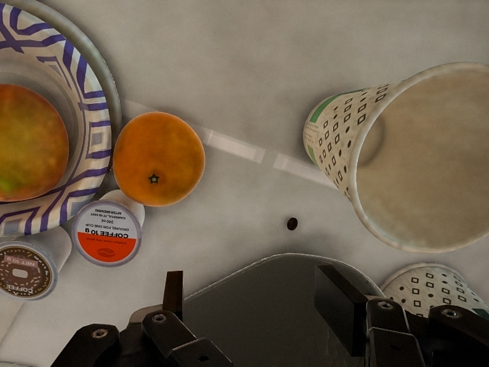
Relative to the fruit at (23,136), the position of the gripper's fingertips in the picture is lower.
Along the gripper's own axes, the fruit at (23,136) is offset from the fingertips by 0.125 m left, 0.071 m up and 0.051 m forward.
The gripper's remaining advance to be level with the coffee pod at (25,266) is 0.073 m.
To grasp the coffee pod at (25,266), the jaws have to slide left.
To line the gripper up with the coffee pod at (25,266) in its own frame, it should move 0.140 m left and 0.018 m down.
